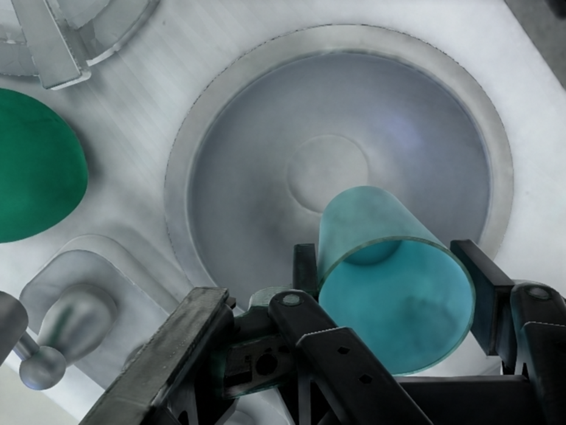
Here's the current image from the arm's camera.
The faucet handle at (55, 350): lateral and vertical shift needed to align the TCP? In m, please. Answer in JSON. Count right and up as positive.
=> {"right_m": -0.125, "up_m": -0.042}
